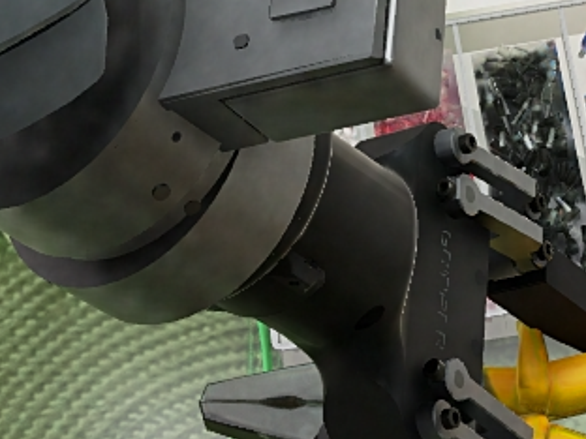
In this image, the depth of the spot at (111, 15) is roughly 555mm.
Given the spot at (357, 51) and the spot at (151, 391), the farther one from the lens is the spot at (151, 391).
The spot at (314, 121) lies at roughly 538mm from the camera.
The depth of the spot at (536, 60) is 856mm.
